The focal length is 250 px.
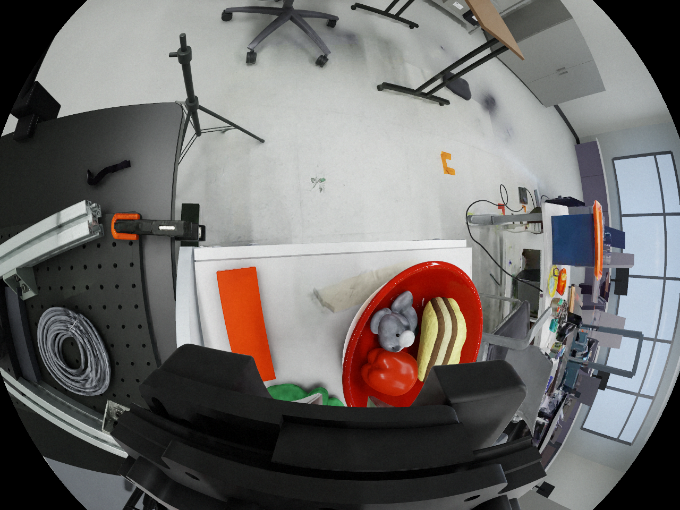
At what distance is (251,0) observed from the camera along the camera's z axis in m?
0.834

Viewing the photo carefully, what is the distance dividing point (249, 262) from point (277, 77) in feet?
3.862

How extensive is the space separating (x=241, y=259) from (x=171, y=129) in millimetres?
233

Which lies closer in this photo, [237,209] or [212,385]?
[212,385]

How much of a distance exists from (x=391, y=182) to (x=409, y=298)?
110.1cm

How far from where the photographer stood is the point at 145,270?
240 millimetres

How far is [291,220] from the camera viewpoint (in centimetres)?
101.3

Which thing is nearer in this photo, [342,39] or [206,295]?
[206,295]

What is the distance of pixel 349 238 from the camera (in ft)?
3.688

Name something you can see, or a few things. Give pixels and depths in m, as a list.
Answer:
- blue box [568,236]: 0.871 m
- desk [489,20]: 0.587 m
- red toy vegetable [398,370]: 0.192 m
- small grey plush animal [403,329]: 0.194 m
- orange red block [249,328]: 0.167 m

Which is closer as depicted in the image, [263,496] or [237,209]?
[263,496]

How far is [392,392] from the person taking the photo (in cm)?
19.4

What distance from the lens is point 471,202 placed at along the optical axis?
1495 millimetres

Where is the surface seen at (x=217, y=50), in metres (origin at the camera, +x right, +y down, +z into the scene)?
(-0.601, -1.005, 0.814)

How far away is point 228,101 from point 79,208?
969 millimetres

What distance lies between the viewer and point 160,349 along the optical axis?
0.811 feet

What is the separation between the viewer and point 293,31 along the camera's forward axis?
961 mm

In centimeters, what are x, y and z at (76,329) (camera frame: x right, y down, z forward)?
(-32.2, 9.0, 16.8)
